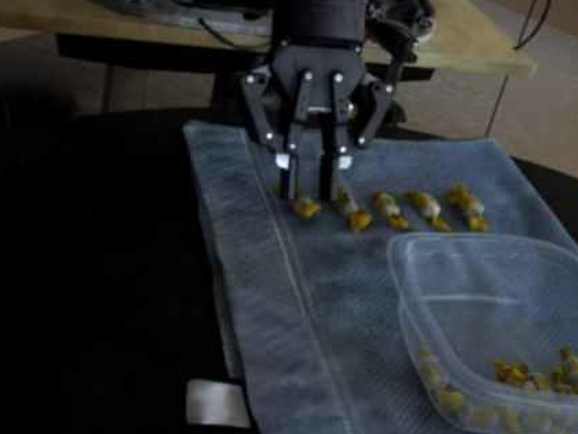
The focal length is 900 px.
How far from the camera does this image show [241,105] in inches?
27.58

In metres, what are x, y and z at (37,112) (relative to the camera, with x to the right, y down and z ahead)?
(-0.647, -0.269, 2.295)

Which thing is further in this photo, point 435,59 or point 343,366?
point 435,59

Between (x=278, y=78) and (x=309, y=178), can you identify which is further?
(x=309, y=178)

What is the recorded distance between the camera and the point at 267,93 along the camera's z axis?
1.138 metres

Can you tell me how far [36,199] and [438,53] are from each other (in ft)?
1.945

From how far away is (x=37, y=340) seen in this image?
565 mm

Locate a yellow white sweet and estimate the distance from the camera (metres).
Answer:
(577, 376), 0.619 metres

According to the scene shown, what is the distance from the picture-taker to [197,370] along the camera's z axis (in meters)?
0.576

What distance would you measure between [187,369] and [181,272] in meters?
0.099

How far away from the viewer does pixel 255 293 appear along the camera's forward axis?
638 millimetres

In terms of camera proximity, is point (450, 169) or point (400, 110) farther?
point (400, 110)

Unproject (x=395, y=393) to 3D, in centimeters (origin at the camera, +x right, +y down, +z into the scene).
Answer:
(6.9, 11.5, 58.9)

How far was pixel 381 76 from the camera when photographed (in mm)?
1184

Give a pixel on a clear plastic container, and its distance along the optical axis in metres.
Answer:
(448, 334), 0.650 metres

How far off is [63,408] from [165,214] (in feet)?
0.727

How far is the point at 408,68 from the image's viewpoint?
118.9cm

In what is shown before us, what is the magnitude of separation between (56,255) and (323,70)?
250 mm

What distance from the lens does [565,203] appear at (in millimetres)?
882
